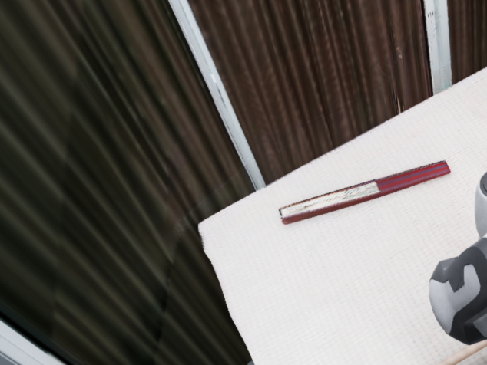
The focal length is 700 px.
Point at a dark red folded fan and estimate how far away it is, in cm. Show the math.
Position in the image: (407, 179)
Endpoints: (281, 216), (448, 167)
Size in the image = √((448 − 281)² + (216 − 167)²) = 174 px
Actual size ≈ 32.2 cm
Depth = focal length × actual size ÷ size in the image = 700 × 32.2 ÷ 174 = 129.5 cm
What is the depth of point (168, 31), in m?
1.15
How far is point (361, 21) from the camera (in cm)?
138.2
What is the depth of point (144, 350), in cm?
153.0
